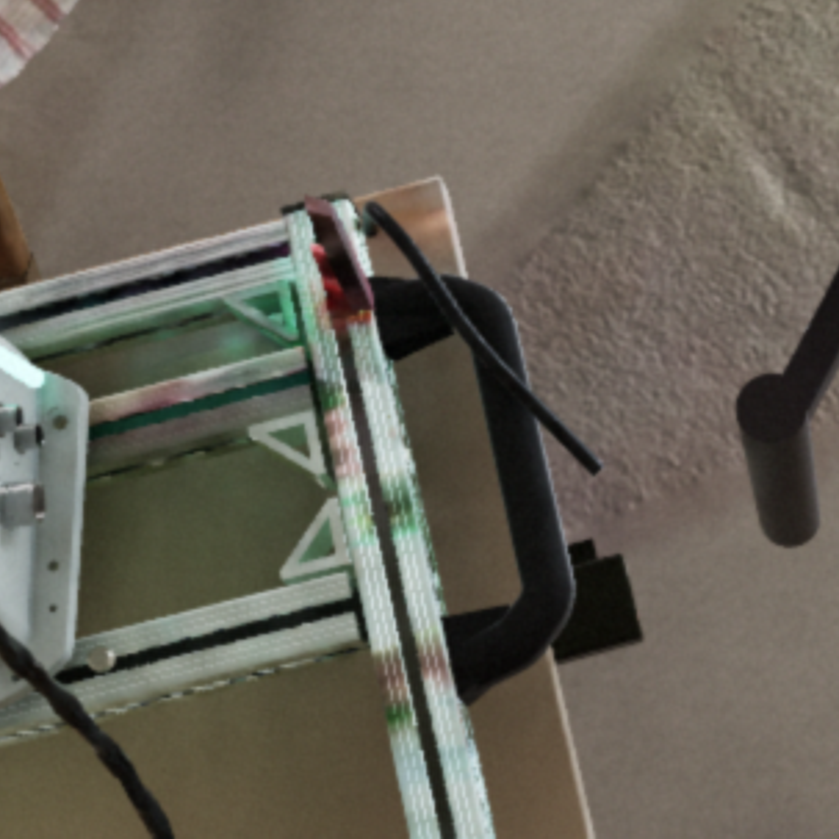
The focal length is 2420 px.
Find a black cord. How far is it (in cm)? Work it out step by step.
Location: (422, 264)
Edge pixels: (362, 208), (601, 467)
Span in the image = √((601 - 362)² + (467 - 208)²) = 352 px
Actual span ≈ 19.5 cm
Depth = focal length × actual span / span in the image = 2420 × 19.5 / 352 = 134.1 cm
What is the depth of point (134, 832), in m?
1.26
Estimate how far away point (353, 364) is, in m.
1.32
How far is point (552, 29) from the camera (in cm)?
236.9
